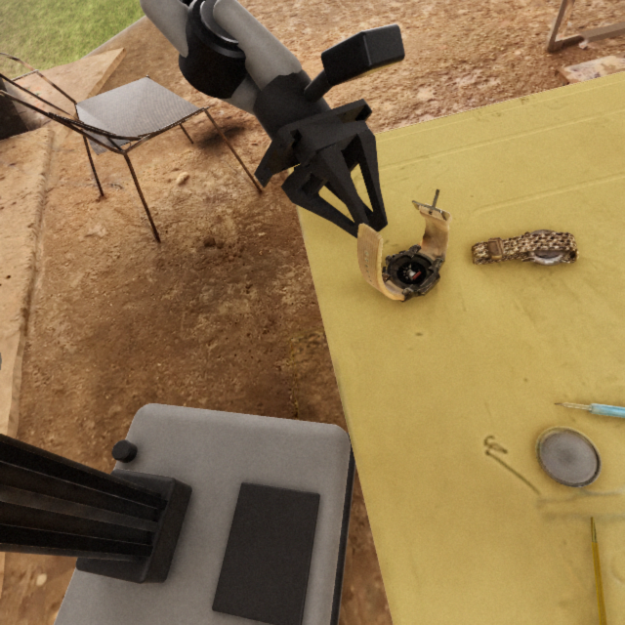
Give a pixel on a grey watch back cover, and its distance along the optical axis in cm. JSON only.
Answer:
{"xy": [563, 447], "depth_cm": 27.7}

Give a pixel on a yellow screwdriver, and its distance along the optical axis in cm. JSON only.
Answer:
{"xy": [600, 581], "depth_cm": 23.4}

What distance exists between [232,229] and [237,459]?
32.74 inches

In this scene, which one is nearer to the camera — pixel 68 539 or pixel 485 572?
pixel 485 572

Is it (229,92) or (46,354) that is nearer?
(229,92)

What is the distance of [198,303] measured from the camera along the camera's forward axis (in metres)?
1.26

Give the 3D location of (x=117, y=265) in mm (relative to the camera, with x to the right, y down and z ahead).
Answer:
(-646, -157, 1399)

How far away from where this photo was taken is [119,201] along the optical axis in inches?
62.22

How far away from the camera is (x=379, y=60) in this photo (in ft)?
0.90

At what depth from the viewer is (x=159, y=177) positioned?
1624mm

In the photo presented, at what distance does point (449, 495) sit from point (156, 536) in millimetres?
588

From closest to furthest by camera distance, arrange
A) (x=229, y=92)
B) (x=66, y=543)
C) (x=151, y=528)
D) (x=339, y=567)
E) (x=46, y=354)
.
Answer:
(x=229, y=92), (x=66, y=543), (x=151, y=528), (x=339, y=567), (x=46, y=354)

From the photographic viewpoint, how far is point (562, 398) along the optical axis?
29.5cm

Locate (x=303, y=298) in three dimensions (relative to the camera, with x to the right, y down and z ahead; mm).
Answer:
(-27, -41, 1219)

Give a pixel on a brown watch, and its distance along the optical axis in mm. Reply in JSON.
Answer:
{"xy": [529, 249], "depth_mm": 350}

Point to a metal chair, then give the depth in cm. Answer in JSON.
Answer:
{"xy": [106, 133], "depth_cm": 117.9}

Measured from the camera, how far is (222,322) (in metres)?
1.21

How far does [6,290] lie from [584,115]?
1592mm

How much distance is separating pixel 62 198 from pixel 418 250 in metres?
1.72

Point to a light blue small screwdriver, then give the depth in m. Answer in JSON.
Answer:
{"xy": [593, 410], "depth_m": 0.282}

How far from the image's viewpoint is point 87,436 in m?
1.09

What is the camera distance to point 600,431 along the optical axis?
0.28 metres
